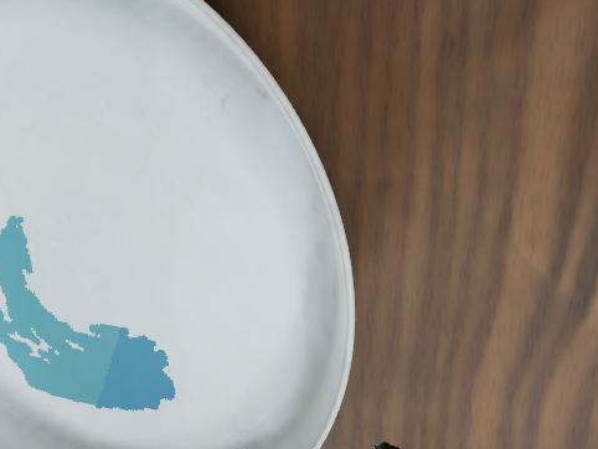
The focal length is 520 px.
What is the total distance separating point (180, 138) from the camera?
0.148 metres

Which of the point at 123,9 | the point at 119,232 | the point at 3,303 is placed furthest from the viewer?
the point at 3,303

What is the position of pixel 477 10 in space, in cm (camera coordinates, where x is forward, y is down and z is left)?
(14.9, -6.2, -5.1)

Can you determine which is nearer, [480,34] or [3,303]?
[480,34]

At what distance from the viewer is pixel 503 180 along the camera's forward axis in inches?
6.34

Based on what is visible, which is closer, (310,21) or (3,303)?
(310,21)

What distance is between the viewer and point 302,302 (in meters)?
0.151

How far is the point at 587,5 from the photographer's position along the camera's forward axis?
143mm

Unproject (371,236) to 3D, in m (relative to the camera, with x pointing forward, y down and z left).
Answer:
(0.174, 0.004, -0.025)

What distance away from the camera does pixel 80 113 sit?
157mm

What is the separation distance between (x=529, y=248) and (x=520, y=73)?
0.182 feet

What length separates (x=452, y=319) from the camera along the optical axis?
17.8 centimetres

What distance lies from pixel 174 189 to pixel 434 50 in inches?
3.43

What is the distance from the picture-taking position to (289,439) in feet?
0.515

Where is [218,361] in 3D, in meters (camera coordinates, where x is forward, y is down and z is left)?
(0.167, 0.044, 0.025)

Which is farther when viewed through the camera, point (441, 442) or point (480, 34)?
point (441, 442)

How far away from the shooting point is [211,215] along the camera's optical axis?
5.98 inches

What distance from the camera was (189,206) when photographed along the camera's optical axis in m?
0.154

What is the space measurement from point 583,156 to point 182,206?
4.79 inches

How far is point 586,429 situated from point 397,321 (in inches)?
3.13

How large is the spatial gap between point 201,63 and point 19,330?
0.123 m

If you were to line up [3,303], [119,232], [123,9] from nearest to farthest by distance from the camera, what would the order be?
[123,9]
[119,232]
[3,303]

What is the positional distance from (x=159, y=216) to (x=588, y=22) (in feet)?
0.446
